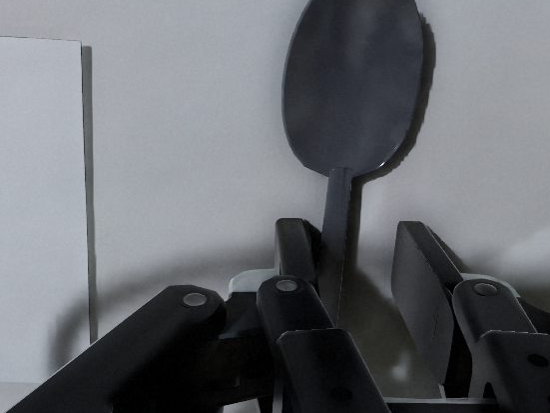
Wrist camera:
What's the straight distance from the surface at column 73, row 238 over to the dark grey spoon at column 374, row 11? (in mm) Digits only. 96
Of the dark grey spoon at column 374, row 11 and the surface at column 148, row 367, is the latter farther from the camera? no
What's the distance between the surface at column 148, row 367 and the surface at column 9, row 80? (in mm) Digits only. 86
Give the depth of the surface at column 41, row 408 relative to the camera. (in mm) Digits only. 87
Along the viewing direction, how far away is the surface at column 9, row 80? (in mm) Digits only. 147
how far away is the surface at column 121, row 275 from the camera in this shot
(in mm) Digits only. 171
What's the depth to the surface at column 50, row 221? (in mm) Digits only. 161
